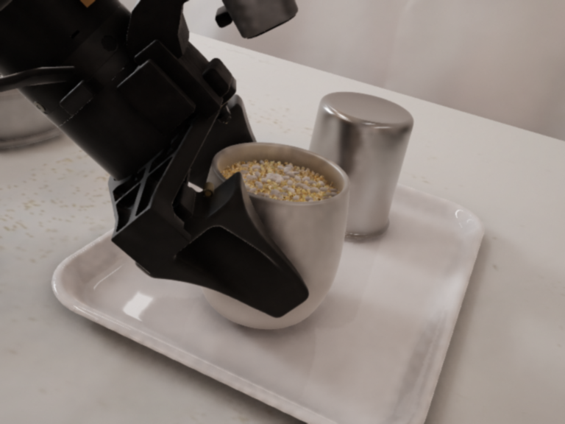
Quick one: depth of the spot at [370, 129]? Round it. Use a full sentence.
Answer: The spot at [370, 129] has a depth from the camera of 37 cm.
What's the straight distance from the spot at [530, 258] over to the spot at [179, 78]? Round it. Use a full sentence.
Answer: Measured in 3D, the distance from the spot at [530, 258] to the spot at [179, 78] is 30 cm.
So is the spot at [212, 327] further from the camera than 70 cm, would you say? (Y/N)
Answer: N
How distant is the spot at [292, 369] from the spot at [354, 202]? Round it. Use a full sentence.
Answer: The 3D distance between the spot at [354, 202] and the spot at [292, 369] comes to 14 cm.
